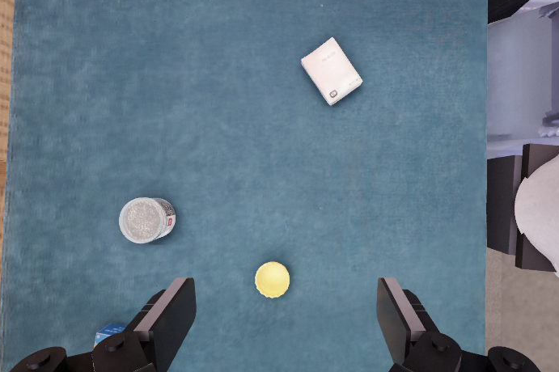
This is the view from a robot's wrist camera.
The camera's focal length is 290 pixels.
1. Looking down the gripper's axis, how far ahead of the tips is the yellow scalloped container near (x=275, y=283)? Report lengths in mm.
246
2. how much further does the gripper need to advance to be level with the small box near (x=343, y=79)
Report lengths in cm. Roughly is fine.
28
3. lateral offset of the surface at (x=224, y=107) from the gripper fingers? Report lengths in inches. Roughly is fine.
left by 4
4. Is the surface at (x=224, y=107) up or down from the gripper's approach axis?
up
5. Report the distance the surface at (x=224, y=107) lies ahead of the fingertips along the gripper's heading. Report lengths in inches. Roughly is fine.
12
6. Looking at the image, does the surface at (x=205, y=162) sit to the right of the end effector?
No.
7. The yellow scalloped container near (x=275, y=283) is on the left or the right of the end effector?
left
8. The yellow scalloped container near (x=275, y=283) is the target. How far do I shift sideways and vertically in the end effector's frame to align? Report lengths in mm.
left by 31, down by 146
